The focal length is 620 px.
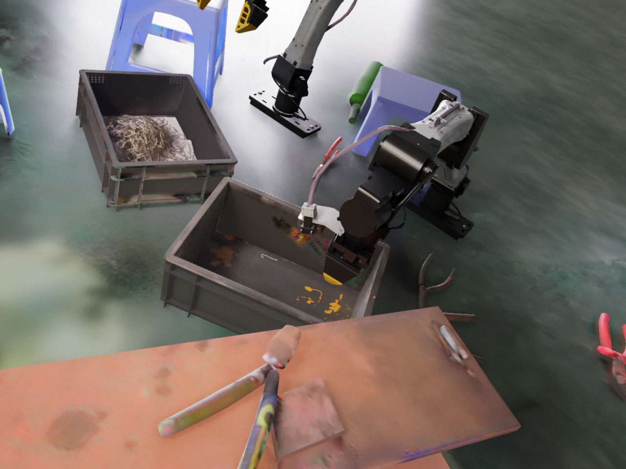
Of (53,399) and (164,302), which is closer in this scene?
(53,399)

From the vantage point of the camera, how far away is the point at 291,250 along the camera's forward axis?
3.919 ft

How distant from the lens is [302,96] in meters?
1.546

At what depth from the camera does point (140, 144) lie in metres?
1.277

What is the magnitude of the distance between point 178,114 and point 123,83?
146 millimetres

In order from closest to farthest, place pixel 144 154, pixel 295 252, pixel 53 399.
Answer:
1. pixel 53 399
2. pixel 295 252
3. pixel 144 154

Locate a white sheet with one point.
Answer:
(177, 141)

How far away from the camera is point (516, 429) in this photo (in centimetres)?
83.6

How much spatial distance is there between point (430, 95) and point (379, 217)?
82.0cm

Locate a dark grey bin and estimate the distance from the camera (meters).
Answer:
(166,88), 1.409 meters

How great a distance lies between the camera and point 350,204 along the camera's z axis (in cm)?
86.5

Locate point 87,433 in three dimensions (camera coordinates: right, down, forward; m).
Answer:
(-0.238, 0.210, 0.656)

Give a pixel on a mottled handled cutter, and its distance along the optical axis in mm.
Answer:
(219, 402), 705 mm

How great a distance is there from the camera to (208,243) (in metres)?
1.181

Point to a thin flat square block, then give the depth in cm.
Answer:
(304, 419), 72.8 cm

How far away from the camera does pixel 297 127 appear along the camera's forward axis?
1559 mm

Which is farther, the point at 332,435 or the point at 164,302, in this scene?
the point at 164,302

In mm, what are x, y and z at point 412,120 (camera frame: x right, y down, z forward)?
(243, -279, 1517)

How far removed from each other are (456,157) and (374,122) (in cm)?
45.9

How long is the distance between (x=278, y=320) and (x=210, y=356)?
221 millimetres

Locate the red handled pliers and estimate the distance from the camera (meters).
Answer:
[603,328], 1.319 meters

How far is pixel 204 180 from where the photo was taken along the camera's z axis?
4.058ft
